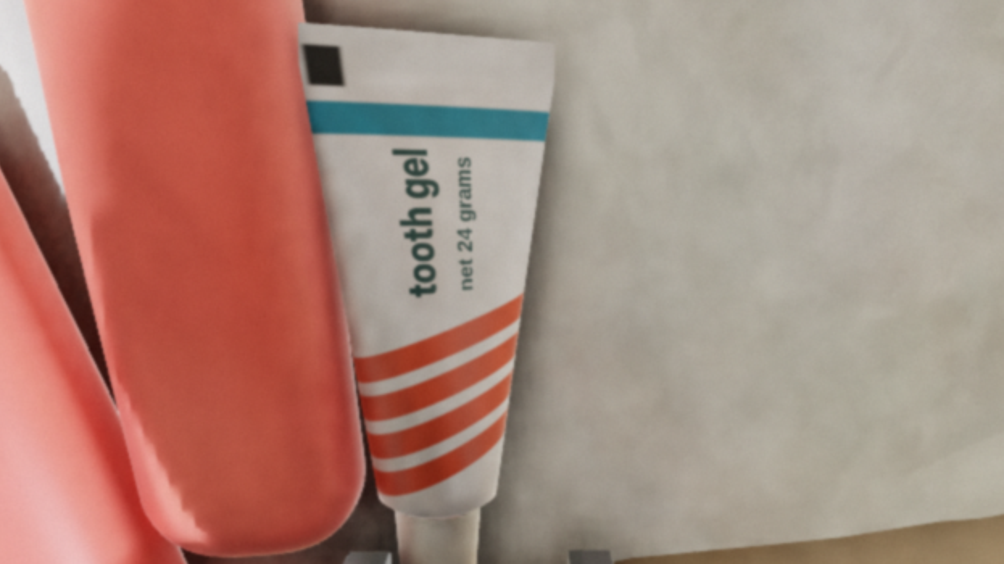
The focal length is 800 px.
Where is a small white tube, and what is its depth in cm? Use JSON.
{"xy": [437, 327], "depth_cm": 12.6}
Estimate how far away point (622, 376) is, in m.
0.146
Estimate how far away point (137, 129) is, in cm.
11.8
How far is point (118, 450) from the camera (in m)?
0.137
